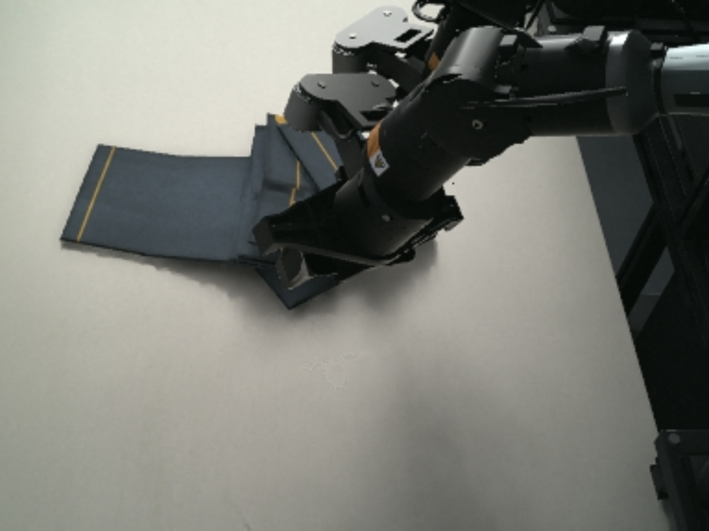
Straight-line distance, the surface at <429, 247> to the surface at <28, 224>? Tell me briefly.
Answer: 36.2 cm
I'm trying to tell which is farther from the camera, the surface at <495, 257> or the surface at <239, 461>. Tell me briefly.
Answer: The surface at <495, 257> is farther.
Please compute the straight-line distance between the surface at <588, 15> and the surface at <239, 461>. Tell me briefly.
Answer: I'd say 63.2 cm.
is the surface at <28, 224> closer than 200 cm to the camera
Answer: Yes.
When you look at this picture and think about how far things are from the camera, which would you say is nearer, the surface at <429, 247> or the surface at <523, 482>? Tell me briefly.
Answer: Looks like the surface at <523, 482>.
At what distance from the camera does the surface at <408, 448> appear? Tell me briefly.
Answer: 91.5 cm, roughly.
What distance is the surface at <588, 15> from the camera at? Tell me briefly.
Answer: Estimated at 121.4 cm.
